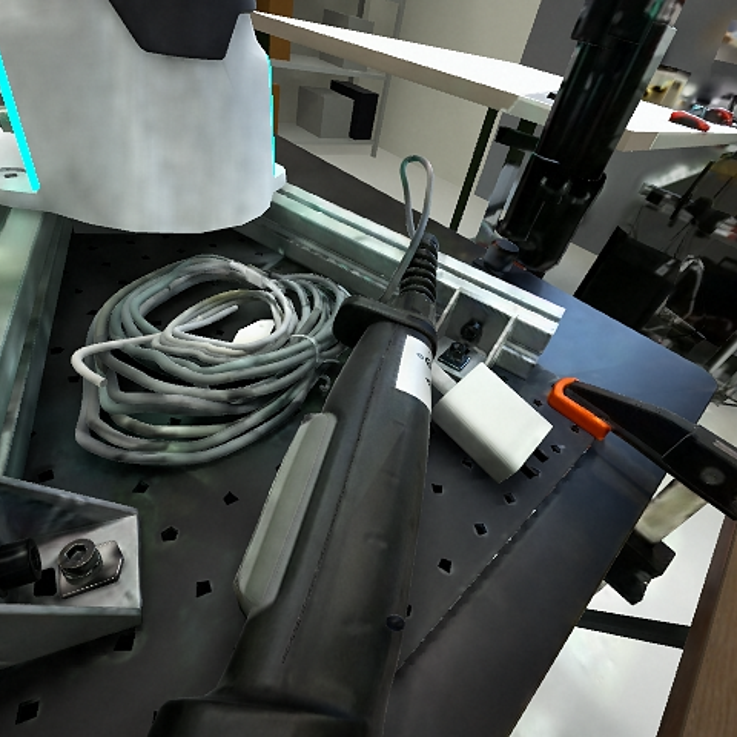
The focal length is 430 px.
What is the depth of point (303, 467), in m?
0.145
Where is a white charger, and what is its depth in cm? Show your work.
Position in the image: (484, 419)
Edges: (460, 446), (511, 390)
Size in the image = sqrt((511 - 460)^2 + (446 - 390)^2) = 76 px
Actual size ≈ 3.9 cm
Distance from the camera = focal length * actual size / size in the image = 430 * 3.9 / 76 = 22.1 cm
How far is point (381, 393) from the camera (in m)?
0.167
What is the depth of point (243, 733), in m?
0.088
